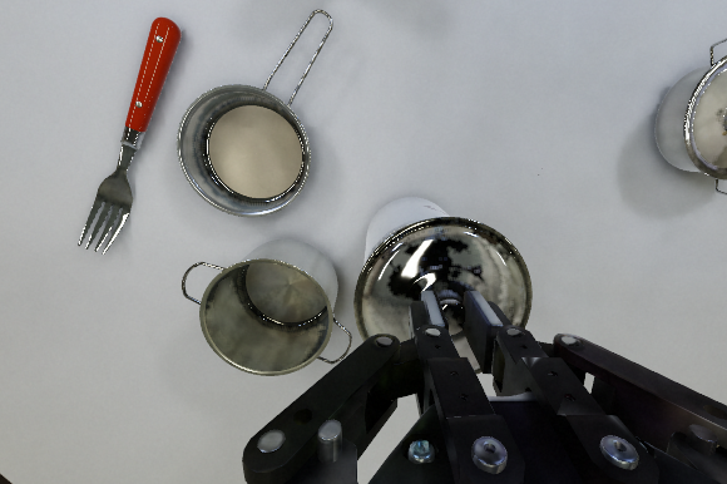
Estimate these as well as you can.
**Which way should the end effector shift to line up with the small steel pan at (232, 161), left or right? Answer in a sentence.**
The side of the gripper that the small steel pan at (232, 161) is on is the left.

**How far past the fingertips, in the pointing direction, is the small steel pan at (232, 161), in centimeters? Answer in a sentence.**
Counting only the direction the gripper points, the small steel pan at (232, 161) is ahead of the jaw tips by 14.3 centimeters.

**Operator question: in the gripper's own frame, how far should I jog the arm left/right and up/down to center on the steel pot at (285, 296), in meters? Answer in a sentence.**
To line the gripper up with the steel pot at (285, 296) in its own frame, it should move 0.124 meters left and 0.056 meters down.

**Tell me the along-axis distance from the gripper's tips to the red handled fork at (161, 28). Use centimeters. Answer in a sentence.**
The axial distance from the jaws to the red handled fork at (161, 28) is 12.8 centimeters.

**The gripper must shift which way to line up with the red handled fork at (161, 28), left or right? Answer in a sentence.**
The red handled fork at (161, 28) lies to the gripper's left.

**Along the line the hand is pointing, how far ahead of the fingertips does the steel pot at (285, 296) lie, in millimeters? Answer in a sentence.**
Along the gripper's pointing direction, the steel pot at (285, 296) lies ahead of the fingertips by 145 millimeters.

